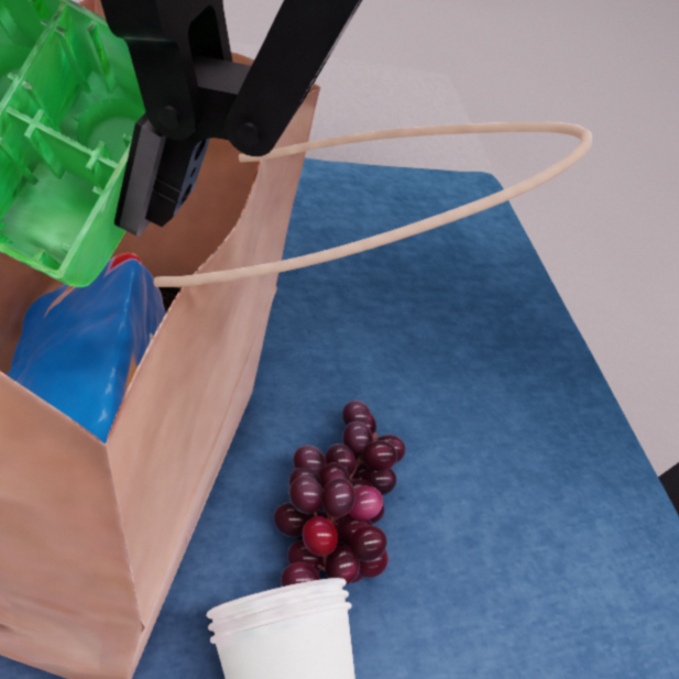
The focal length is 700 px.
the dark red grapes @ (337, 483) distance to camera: 0.42 m
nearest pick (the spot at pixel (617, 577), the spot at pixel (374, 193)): the spot at pixel (617, 577)
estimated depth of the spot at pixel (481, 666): 0.43 m
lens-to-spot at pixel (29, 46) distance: 0.20 m
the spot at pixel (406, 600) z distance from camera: 0.44 m
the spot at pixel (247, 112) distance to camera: 0.15 m
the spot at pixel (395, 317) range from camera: 0.59 m
